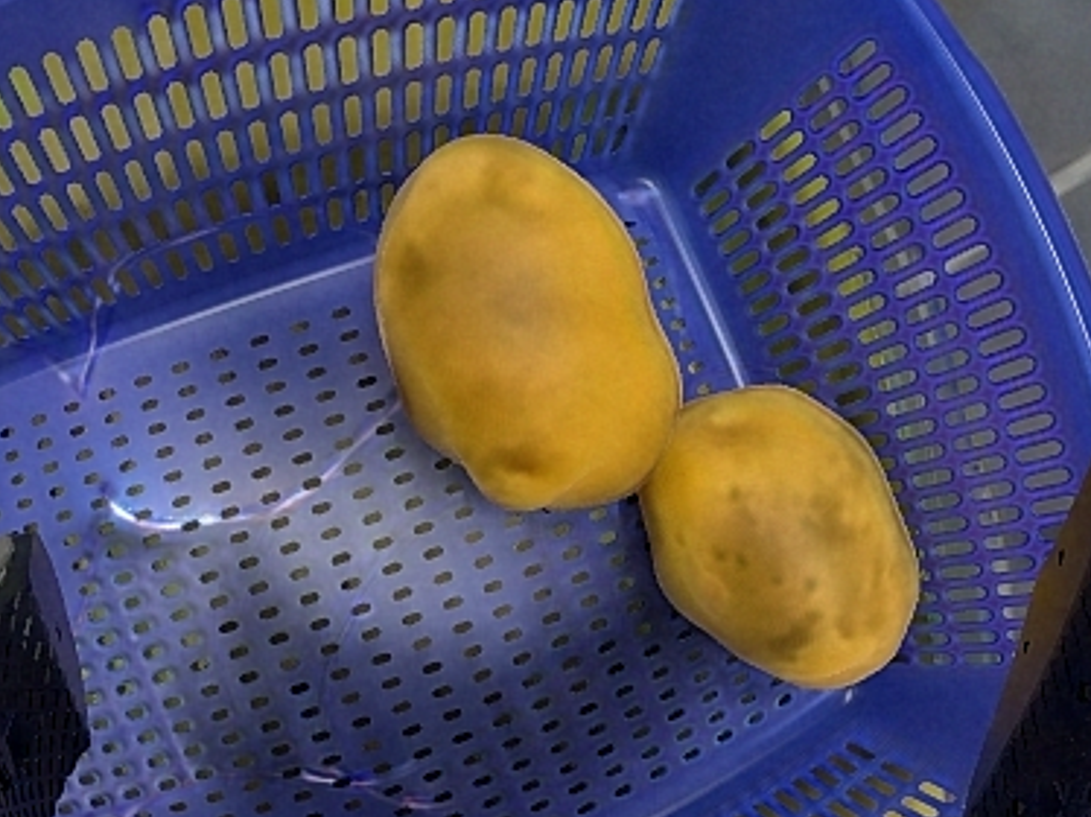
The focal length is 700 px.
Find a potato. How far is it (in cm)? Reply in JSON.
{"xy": [482, 313], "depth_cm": 13.1}
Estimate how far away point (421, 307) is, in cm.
13.6
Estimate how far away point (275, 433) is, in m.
0.182
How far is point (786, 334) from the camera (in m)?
0.194
